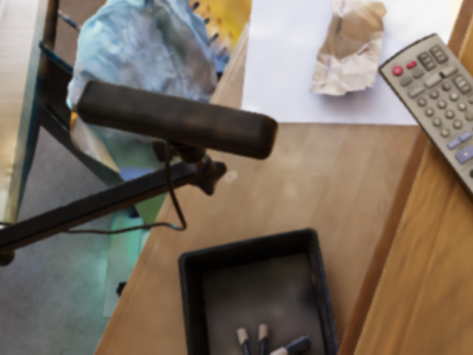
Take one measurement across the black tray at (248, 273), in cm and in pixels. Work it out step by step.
Physical size: about 17.1 cm
Edge pixels: (182, 307), (328, 290)
Size in pixels = sqrt((328 - 182)^2 + (307 - 290)^2) = 147 px
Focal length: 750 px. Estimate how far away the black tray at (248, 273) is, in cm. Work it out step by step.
Depth = focal length * physical size / size in pixels = 750 * 17.1 / 147 = 87.2 cm
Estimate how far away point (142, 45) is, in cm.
102.6
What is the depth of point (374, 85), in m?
1.002
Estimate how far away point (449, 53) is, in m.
0.525
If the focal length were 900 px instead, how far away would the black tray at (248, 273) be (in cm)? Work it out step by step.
Depth = focal length * physical size / size in pixels = 900 * 17.1 / 147 = 104.7 cm
